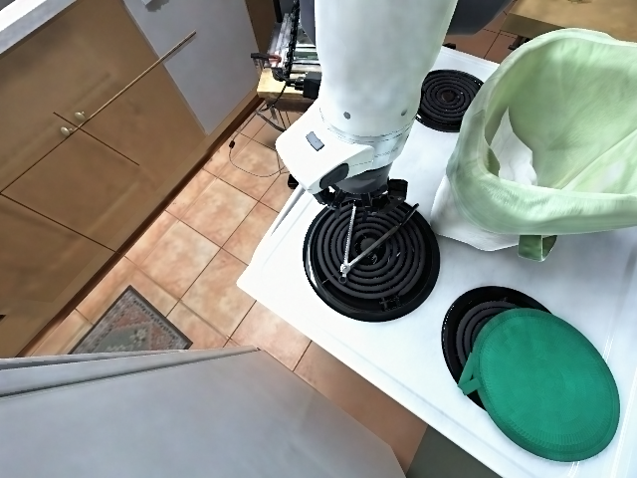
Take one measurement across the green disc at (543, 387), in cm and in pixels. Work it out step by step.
Physical size ≈ 18.8 cm
Edge pixels: (501, 431), (589, 341)
Size in pixels = √((589 - 501)² + (431 - 341)²) = 126 px
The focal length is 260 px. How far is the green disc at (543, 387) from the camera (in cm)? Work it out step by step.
Distance = focal length × physical size / size in pixels = 260 × 18.8 / 126 = 38.8 cm
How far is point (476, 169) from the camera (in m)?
0.278
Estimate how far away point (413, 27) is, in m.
0.137
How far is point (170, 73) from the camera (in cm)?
123.4
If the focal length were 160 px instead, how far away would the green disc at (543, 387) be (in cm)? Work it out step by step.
Distance = focal length × physical size / size in pixels = 160 × 18.8 / 126 = 23.9 cm
